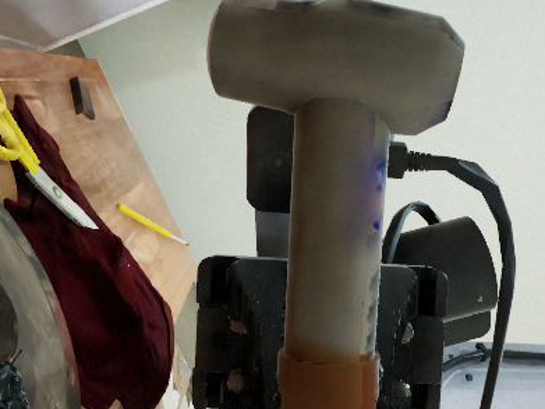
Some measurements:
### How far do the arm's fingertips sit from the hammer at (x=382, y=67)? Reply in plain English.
Approximately 0.071 m.

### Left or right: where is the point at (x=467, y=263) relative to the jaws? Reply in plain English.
Right, no doubt.

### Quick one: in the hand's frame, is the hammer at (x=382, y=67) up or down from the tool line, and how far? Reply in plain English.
Go 0.055 m up.

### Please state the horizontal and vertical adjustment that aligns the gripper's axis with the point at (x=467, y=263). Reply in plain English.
Go 0.087 m right and 0.032 m down.

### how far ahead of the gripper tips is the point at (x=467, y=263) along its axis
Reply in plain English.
Still 0.194 m.

